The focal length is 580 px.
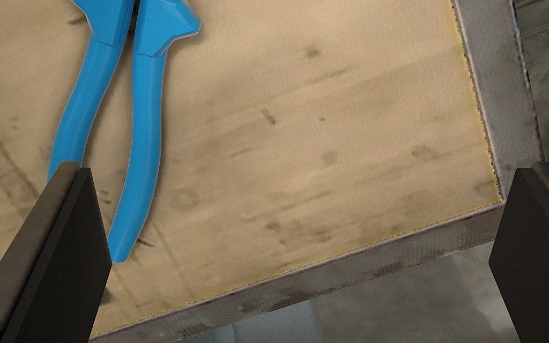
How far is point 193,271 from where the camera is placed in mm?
308

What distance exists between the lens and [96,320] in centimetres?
32.3

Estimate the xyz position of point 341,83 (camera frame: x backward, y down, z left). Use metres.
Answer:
(-0.258, -0.039, -0.030)

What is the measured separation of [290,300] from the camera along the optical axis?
32.1 centimetres

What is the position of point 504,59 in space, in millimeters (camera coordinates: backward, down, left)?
(-256, -49, -101)

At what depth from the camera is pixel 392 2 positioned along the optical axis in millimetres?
242

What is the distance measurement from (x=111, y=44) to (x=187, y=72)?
36 mm

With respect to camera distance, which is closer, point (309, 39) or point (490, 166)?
point (309, 39)

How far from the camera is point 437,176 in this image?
284mm

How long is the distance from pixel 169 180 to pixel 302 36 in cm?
9.4

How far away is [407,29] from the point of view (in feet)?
0.812

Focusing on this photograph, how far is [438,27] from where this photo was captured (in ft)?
0.812

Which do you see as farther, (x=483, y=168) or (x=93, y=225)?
(x=483, y=168)

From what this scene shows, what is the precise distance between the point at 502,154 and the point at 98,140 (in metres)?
0.191

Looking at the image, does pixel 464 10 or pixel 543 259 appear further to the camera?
pixel 464 10

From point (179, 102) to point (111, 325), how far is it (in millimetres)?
142

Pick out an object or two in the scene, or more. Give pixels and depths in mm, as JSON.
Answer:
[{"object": "blue handled pliers", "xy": [147, 105], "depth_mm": 246}]

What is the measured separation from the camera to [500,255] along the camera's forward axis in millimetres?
130
